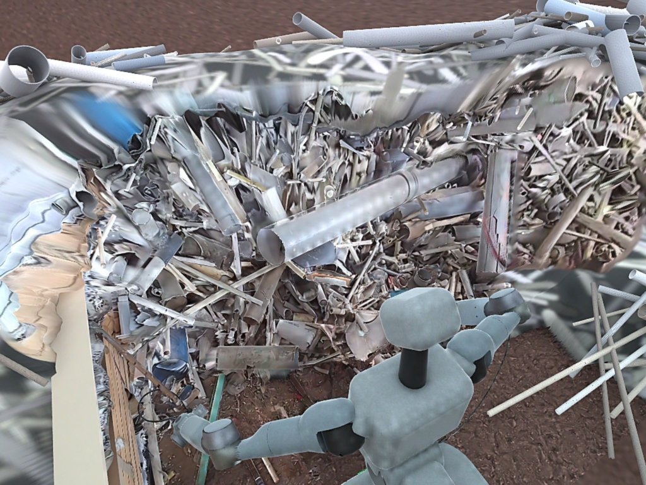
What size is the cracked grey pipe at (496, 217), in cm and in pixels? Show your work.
Physical size ≈ 74.1 cm
Edge pixels: (490, 279), (504, 146)
Size in pixels = √((504 - 490)² + (279 - 146)²) = 134 px
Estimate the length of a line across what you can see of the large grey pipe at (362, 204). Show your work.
Physical size ≈ 17.4 cm
Edge pixels: (355, 188), (370, 220)
Size in pixels = √((370 - 355)² + (220 - 188)²) = 35 px
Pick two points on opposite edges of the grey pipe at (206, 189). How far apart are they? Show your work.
Physical size ≈ 42.0 cm
Edge pixels: (186, 156), (234, 233)
Size in pixels = √((234 - 186)² + (233 - 156)²) = 91 px
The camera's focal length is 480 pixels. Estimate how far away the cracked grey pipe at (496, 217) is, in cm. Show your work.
Distance = focal length · physical size / size in pixels = 480 · 74.1 / 134 = 265.4 cm
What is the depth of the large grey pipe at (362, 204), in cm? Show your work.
Distance = focal length · physical size / size in pixels = 480 · 17.4 / 35 = 238.6 cm
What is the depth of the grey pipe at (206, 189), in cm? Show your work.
Distance = focal length · physical size / size in pixels = 480 · 42.0 / 91 = 221.5 cm
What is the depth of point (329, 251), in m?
2.302
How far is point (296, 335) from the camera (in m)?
2.108
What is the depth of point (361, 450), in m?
1.428
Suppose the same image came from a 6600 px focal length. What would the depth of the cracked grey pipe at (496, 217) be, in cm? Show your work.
Distance = focal length · physical size / size in pixels = 6600 · 74.1 / 134 = 3649.7 cm
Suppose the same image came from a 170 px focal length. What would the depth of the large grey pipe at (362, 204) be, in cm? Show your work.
Distance = focal length · physical size / size in pixels = 170 · 17.4 / 35 = 84.5 cm
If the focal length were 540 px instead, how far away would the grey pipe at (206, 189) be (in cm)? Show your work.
Distance = focal length · physical size / size in pixels = 540 · 42.0 / 91 = 249.2 cm
